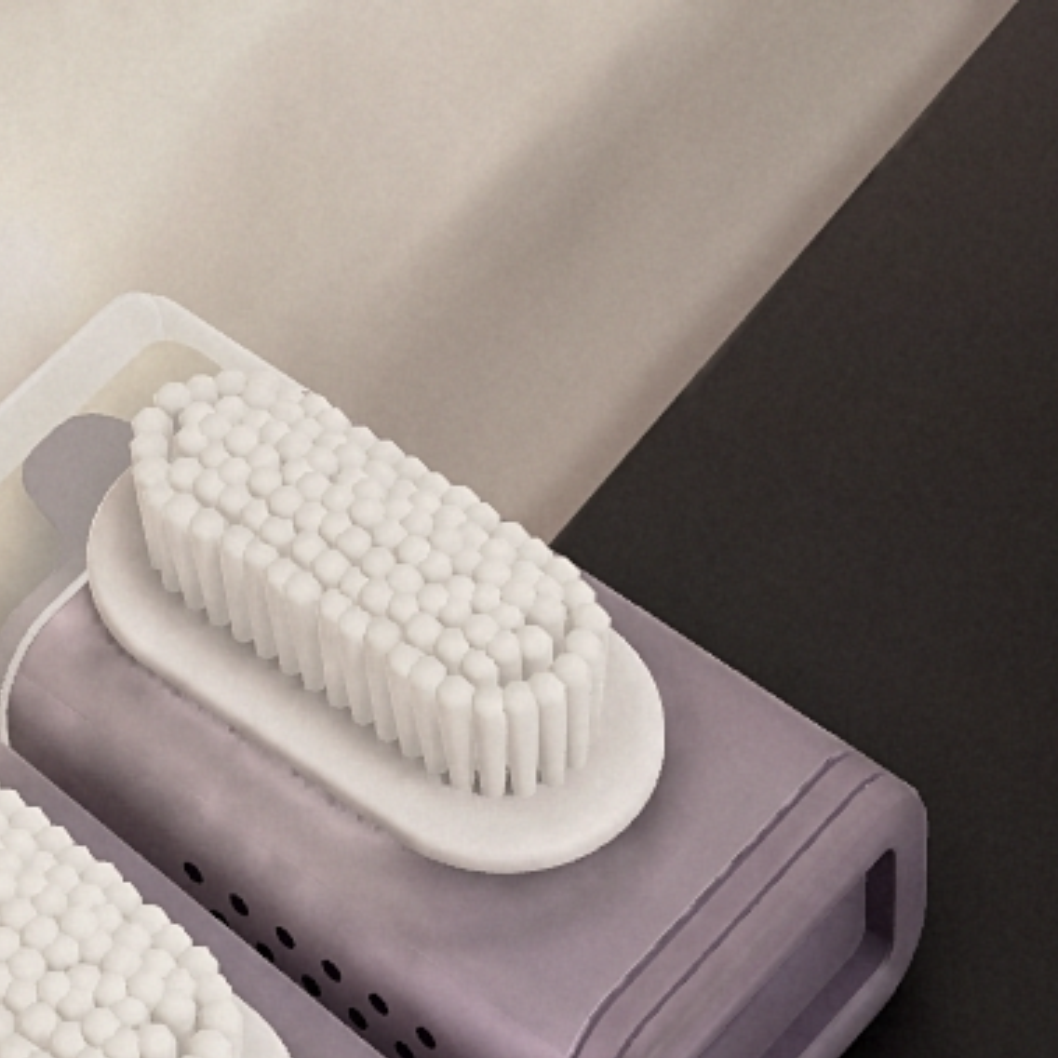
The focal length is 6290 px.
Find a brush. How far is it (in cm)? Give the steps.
Position in the image: (526, 755)
Edge pixels: (131, 456), (641, 809)
Apparent size = √((641 - 131)² + (809 - 456)²) = 620 px
Real size ≈ 8.6 cm
Distance from the camera = focal length · real size / apparent size = 6290 · 8.6 / 620 = 87.2 cm
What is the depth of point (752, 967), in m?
0.84
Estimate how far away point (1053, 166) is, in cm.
98.9
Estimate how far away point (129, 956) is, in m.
0.81
